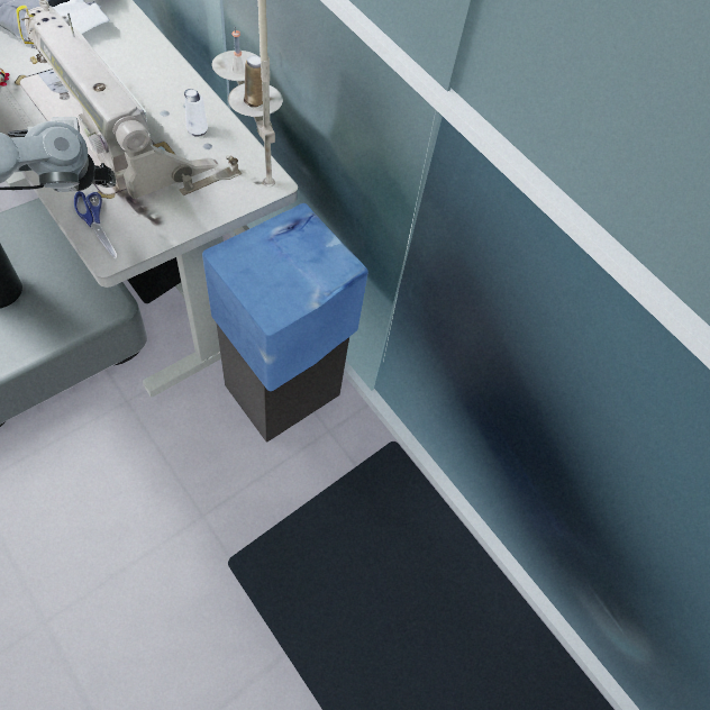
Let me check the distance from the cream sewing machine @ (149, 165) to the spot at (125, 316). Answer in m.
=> ~0.60 m
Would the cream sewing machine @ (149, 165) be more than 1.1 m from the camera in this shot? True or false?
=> true
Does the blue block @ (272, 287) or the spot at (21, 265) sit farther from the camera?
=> the spot at (21, 265)
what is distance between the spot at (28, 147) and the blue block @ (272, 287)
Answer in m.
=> ~0.65 m
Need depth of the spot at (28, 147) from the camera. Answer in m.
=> ~1.11 m
